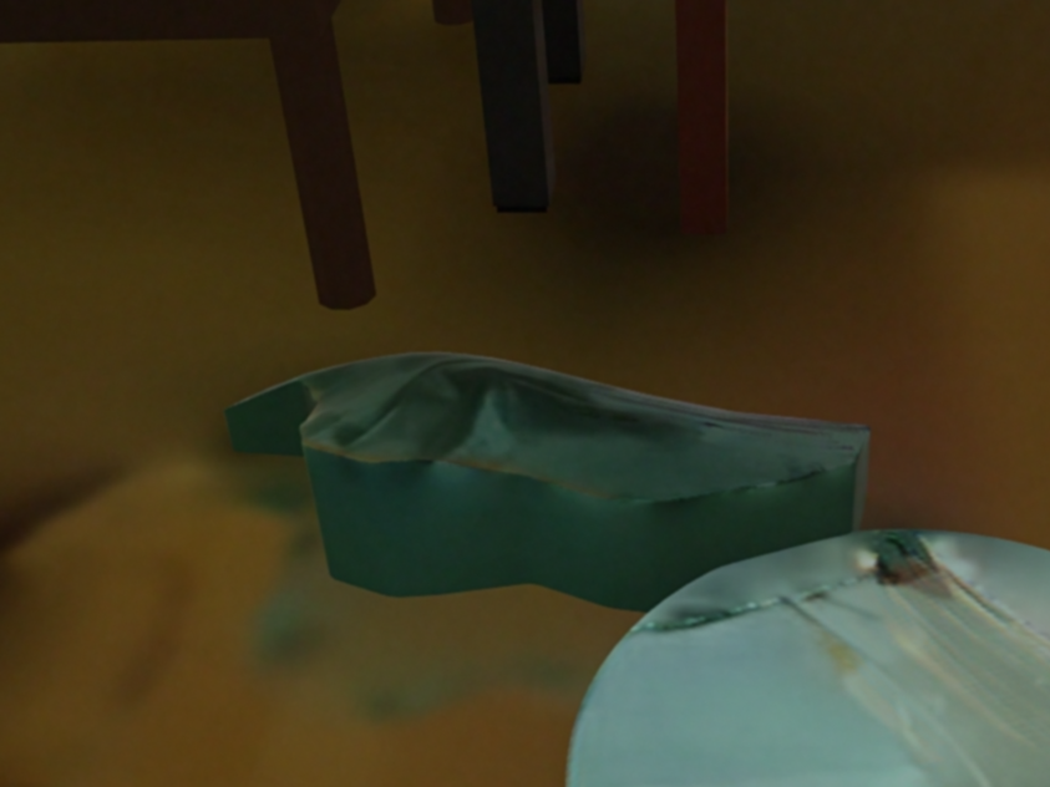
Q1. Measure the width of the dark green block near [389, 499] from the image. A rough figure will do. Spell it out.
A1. fourteen centimetres

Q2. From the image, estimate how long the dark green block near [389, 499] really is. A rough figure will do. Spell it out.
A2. thirty-four centimetres

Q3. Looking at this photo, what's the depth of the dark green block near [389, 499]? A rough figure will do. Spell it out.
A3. ninety-six centimetres

